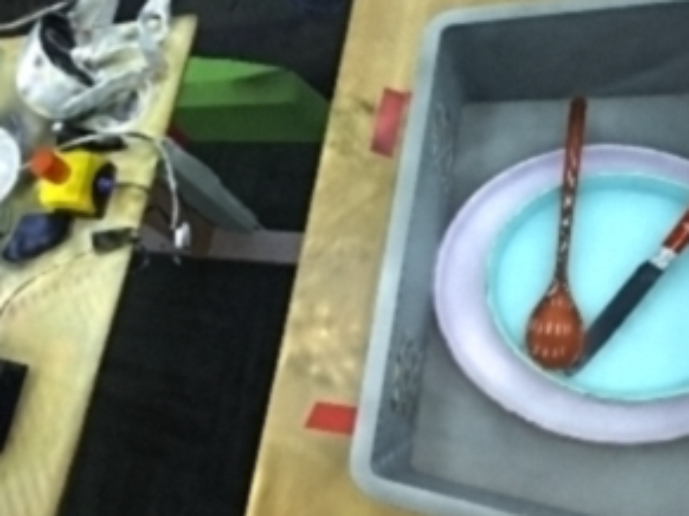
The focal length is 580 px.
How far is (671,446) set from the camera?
48.2cm

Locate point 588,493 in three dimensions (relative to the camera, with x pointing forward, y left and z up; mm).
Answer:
(486, -190, -179)

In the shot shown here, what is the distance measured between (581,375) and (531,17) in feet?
0.937

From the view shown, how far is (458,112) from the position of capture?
59.9 cm

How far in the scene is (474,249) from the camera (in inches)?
22.28

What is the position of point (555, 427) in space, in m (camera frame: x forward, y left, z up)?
(0.493, -0.169, -0.132)

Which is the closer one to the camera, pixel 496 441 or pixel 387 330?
pixel 387 330

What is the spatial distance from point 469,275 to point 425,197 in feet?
0.319

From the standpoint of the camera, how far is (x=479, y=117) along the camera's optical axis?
609 millimetres

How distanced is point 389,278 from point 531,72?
0.799ft

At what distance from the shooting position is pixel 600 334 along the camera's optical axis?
1.662 feet

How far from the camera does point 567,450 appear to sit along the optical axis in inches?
19.61

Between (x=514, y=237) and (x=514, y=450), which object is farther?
(x=514, y=237)

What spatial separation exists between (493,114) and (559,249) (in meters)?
0.158

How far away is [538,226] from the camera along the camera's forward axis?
0.554m

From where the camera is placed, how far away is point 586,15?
19.23 inches

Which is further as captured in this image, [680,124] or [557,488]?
[680,124]

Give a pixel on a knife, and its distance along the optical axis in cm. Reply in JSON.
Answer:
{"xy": [630, 292], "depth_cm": 50.5}
